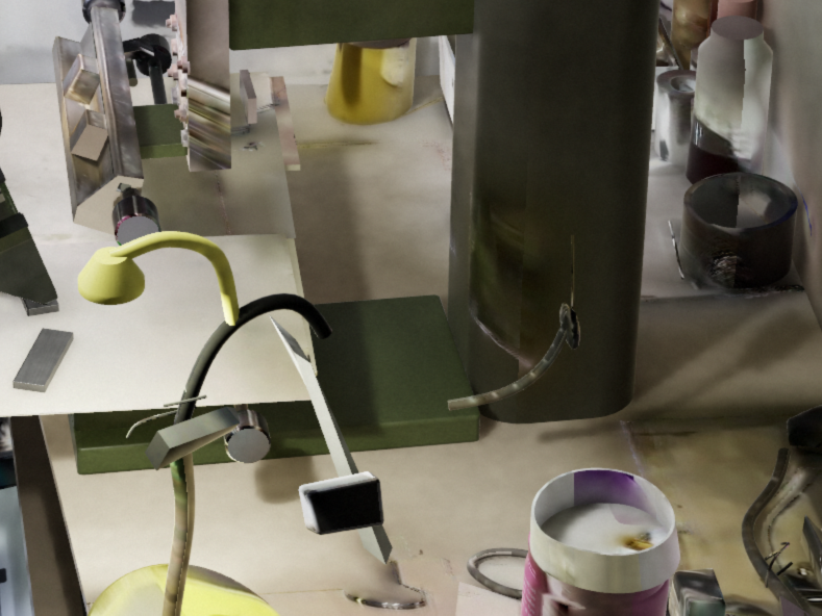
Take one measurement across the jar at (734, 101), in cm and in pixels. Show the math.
Physical size ≈ 6.1 cm
Opposite edges: (693, 97), (768, 105)
Apparent size = √((768 − 693)² + (105 − 97)²) = 75 px
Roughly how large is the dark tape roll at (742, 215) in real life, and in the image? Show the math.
Physical size ≈ 9.0 cm
Opposite edges: (681, 225), (794, 235)
Apparent size = √((794 − 681)² + (235 − 225)²) = 113 px
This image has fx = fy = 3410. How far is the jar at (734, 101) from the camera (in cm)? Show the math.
Depth = focal length × physical size / apparent size = 3410 × 6.1 / 75 = 277.3 cm
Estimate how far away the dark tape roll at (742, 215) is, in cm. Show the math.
Depth = focal length × physical size / apparent size = 3410 × 9.0 / 113 = 271.6 cm
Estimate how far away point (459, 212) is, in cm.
254.5
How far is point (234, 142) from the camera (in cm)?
268.4
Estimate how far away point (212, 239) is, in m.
2.557
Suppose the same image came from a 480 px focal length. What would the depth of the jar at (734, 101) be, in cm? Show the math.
Depth = focal length × physical size / apparent size = 480 × 6.1 / 75 = 39.0 cm
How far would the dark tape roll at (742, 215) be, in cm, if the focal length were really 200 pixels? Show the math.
Depth = focal length × physical size / apparent size = 200 × 9.0 / 113 = 15.9 cm
